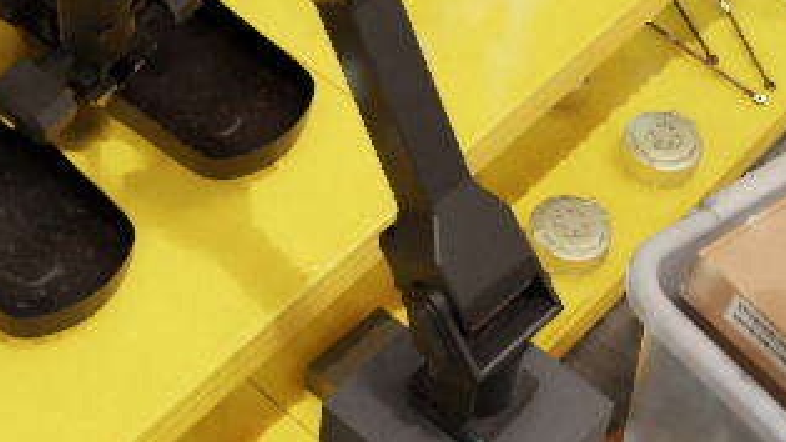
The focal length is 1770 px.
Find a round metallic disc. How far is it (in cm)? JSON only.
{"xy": [572, 223], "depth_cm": 202.3}
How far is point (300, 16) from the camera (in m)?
1.576
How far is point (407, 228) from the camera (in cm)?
109.6
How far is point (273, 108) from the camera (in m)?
1.472
